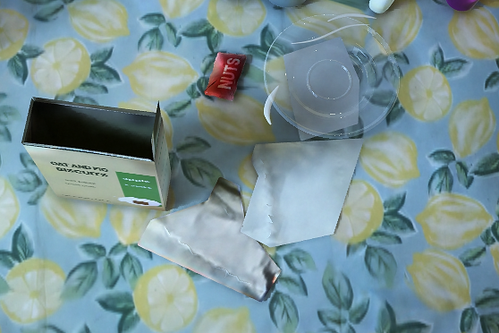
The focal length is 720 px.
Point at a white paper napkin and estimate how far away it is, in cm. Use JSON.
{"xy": [315, 190], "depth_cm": 87.5}
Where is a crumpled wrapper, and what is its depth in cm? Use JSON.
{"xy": [199, 241], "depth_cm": 84.8}
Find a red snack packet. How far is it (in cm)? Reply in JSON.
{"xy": [232, 68], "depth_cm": 91.5}
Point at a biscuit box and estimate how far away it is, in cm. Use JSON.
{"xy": [76, 167], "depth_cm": 74.9}
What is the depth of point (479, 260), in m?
0.853
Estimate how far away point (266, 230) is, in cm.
85.1
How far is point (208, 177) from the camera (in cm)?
87.8
